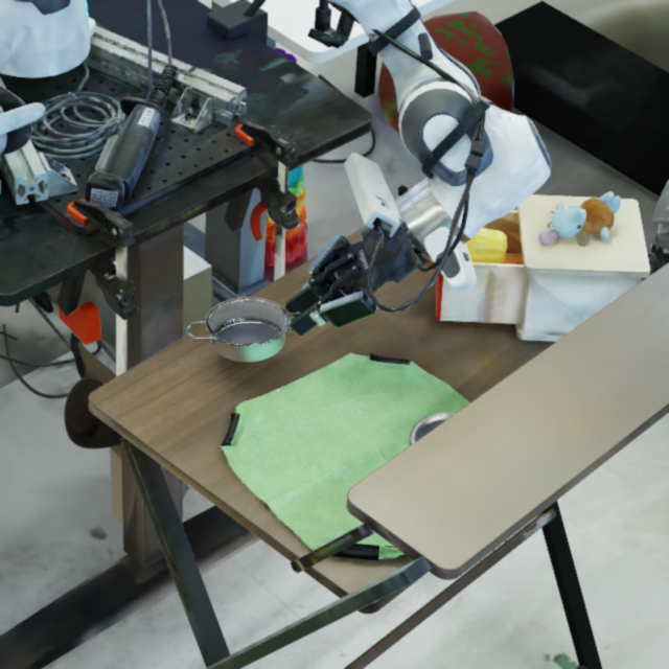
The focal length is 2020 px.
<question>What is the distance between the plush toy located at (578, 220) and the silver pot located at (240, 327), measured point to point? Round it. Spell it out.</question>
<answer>forty-two centimetres</answer>
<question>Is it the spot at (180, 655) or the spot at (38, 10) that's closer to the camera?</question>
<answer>the spot at (38, 10)</answer>
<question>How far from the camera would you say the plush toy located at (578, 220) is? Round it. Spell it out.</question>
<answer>two hundred forty centimetres</answer>
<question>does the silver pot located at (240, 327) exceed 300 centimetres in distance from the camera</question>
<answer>no</answer>
